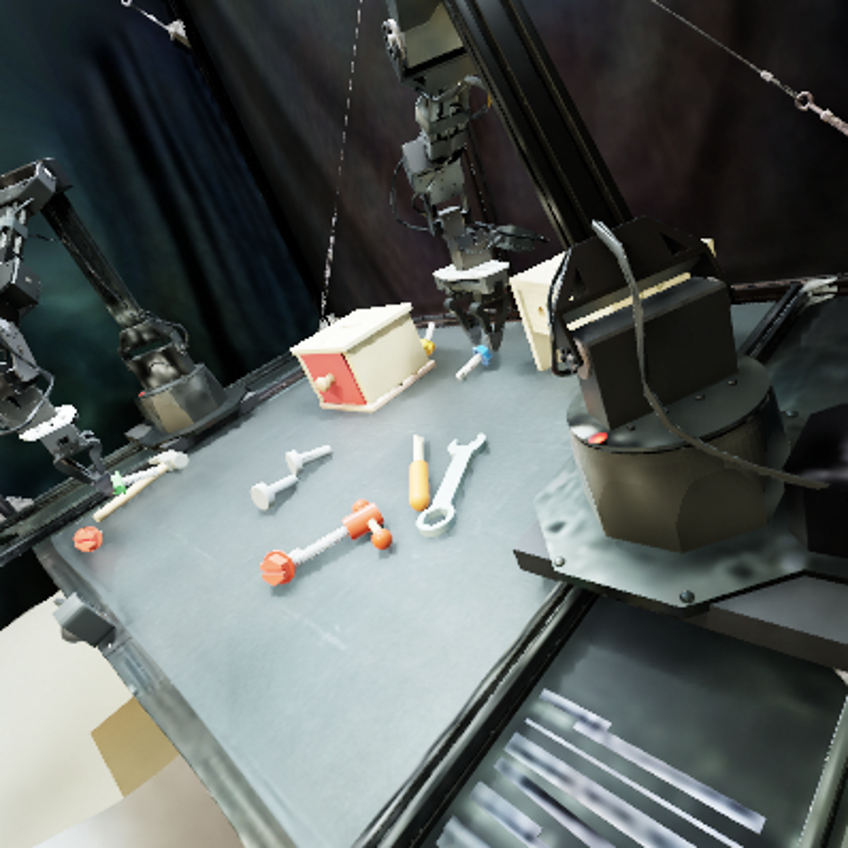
For the wooden box near (393, 350), the width is 19 cm.
For the light grey wrench versus the wooden box near (393, 350), the deeper object is the wooden box.
